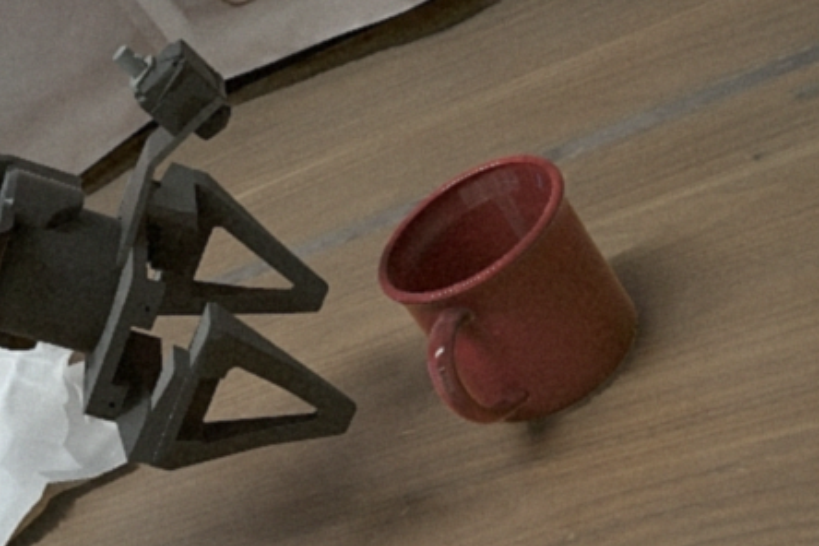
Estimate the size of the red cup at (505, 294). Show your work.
Actual size: about 11.4 cm
Edges: (445, 184), (568, 407)
Size in pixels = sqrt((568 - 445)^2 + (407 - 184)^2) = 255 px
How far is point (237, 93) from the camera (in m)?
1.118
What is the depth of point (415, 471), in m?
0.655
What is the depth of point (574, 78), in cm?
83.3
